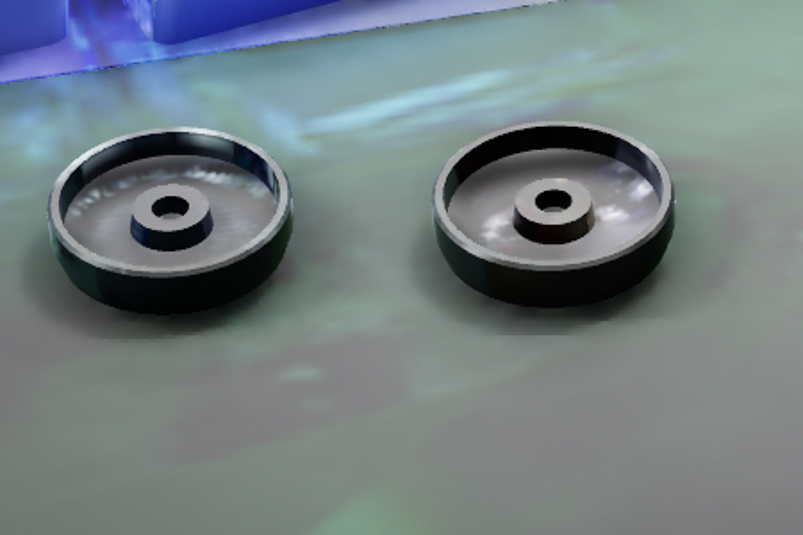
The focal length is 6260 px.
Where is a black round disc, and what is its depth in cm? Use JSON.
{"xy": [136, 230], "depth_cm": 163.9}
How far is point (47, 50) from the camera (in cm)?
172.6
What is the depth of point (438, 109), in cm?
170.5
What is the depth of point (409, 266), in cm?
164.9
